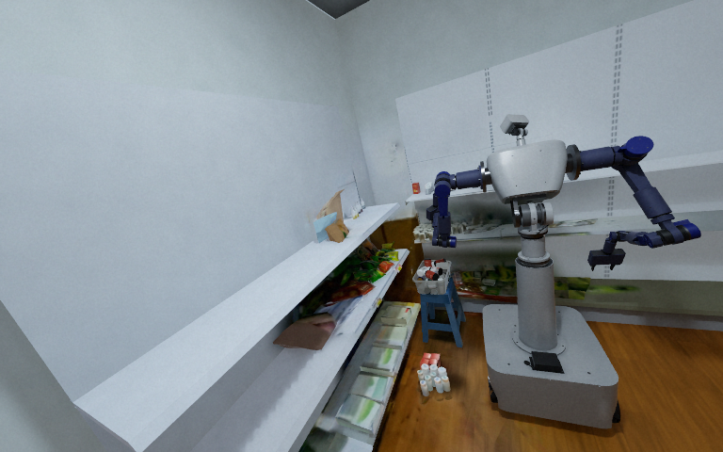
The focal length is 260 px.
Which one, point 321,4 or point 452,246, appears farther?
point 321,4

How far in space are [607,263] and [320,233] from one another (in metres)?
1.696

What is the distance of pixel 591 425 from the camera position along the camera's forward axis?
121.8cm

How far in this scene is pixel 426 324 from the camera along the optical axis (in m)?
1.998

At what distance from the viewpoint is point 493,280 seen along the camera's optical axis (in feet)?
7.395

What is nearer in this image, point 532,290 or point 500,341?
point 532,290

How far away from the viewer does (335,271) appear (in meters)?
1.688

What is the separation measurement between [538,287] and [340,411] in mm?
1246

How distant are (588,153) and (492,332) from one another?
42.73 inches

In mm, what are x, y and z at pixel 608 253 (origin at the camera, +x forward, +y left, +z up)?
(1461, -1416, -159)

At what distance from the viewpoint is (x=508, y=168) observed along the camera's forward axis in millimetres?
1237

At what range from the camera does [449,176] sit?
1.431 metres

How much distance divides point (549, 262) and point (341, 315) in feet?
3.643

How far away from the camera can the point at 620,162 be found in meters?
1.119

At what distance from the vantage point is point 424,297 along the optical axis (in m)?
1.944

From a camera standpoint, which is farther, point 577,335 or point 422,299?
point 422,299

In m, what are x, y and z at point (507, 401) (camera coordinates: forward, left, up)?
(1.346, -0.772, -0.926)
